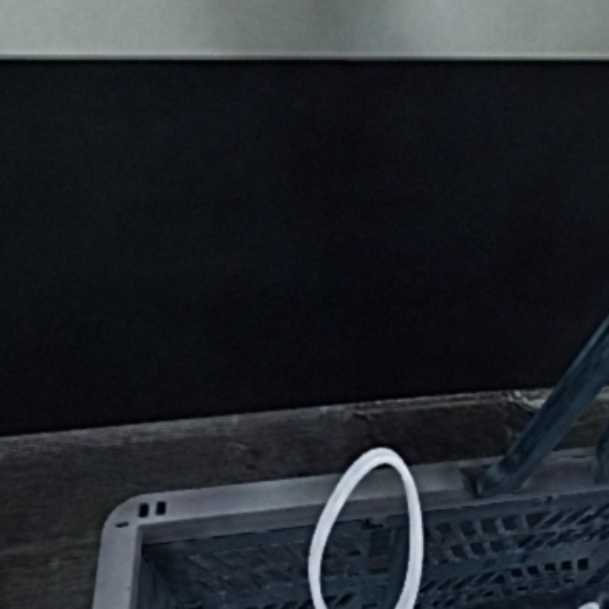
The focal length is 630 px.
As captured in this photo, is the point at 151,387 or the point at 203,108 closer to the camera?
the point at 203,108

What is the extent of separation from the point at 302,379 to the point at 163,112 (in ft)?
0.600

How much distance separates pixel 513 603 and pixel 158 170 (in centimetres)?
27.2

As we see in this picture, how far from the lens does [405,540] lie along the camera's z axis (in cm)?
23.5

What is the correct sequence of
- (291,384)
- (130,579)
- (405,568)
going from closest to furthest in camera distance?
(130,579)
(405,568)
(291,384)

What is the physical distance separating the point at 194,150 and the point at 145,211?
3.8 centimetres

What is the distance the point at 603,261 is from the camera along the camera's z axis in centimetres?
31.7

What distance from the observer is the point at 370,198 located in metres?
0.279

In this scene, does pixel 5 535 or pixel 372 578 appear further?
pixel 5 535

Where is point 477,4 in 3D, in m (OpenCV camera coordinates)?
(0.043, -0.075, 0.156)

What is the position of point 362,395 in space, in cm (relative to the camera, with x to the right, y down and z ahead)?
(3.7, 5.8, 39.6)

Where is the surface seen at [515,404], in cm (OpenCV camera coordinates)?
(13.9, 6.6, 40.3)

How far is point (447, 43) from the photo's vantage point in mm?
163

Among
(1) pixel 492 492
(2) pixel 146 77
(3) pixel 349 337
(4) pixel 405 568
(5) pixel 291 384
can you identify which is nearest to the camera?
(1) pixel 492 492

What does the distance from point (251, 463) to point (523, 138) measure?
0.781 feet

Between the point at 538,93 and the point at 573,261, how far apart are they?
106 millimetres

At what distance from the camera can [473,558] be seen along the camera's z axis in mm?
259

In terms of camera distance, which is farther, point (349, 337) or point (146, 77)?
point (349, 337)

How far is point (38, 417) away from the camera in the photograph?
0.382 metres

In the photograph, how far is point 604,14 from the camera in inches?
6.26

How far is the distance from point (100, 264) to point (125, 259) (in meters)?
0.011

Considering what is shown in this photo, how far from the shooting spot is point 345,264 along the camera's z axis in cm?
30.8

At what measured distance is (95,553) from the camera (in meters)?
0.349
